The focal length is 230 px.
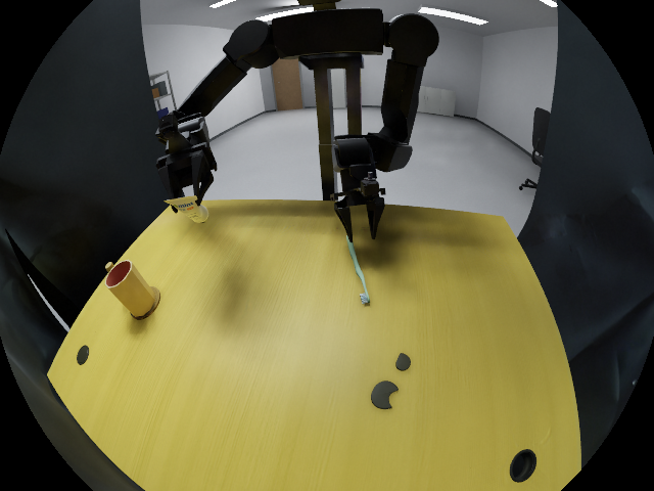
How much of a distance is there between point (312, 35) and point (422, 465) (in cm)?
82.3

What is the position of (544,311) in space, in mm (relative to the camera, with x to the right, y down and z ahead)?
(469, 142, 335)

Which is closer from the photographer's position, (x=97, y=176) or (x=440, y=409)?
(x=440, y=409)

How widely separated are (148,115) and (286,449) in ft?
4.35

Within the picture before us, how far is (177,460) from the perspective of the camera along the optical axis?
0.19 m

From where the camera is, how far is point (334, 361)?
0.33 metres

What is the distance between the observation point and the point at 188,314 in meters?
0.41

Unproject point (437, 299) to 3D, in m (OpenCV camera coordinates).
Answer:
(0.212, 0.102, 0.404)

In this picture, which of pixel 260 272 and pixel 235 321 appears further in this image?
pixel 260 272

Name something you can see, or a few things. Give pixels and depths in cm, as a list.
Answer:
- black crescent (382,393): 28.5 cm
- light green toothbrush (367,299): 40.7 cm
- white toothpaste tube (191,207): 32.0 cm
- beige cup (125,289): 34.2 cm

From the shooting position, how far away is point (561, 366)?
0.780 ft

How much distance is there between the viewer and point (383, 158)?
1.897ft

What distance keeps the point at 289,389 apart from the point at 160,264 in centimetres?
48.1

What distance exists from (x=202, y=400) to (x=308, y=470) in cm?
19.4

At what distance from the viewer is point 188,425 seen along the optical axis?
24.3 centimetres

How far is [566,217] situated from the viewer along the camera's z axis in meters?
0.61

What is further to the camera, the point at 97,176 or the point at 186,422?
the point at 97,176

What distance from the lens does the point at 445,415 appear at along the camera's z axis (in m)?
0.24
